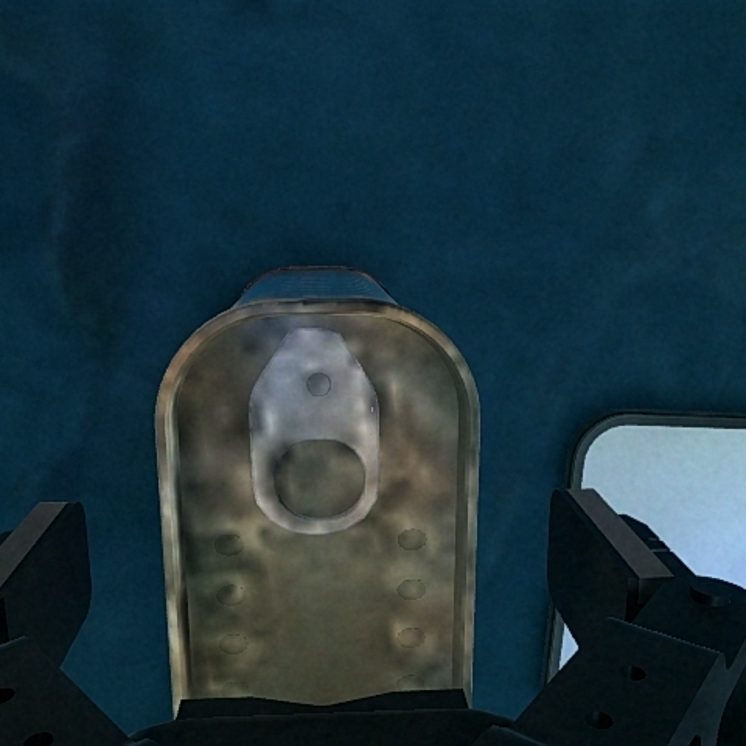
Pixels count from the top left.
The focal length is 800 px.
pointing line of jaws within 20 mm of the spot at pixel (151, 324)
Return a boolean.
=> False
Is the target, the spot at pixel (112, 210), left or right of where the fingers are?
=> Left.
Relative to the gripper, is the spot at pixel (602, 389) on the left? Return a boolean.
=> False
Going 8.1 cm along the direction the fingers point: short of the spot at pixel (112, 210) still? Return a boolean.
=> False
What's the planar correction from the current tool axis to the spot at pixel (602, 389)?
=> Right by 7.7 cm, then up by 1.1 cm.
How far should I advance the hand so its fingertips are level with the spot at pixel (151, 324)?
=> 6.3 cm.
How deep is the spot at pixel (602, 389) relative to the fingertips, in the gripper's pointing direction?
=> 6.4 cm.
